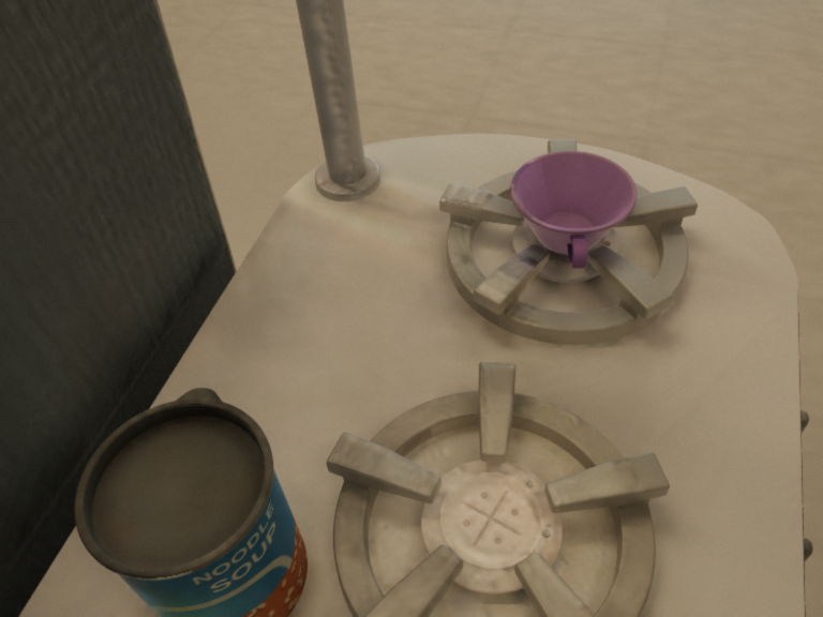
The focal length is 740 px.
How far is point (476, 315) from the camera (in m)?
0.386
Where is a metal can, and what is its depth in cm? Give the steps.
Position in the image: (191, 537)
Edges: (91, 555), (281, 488)
Size in the image = sqrt((281 - 91)^2 + (555 - 488)^2) = 201 px
Actual size: about 6.2 cm
Depth = focal length * actual size / size in the image = 740 * 6.2 / 201 = 22.8 cm
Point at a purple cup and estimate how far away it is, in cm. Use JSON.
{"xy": [578, 198], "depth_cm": 40.5}
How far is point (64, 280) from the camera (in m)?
0.363
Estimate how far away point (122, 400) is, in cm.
43.8
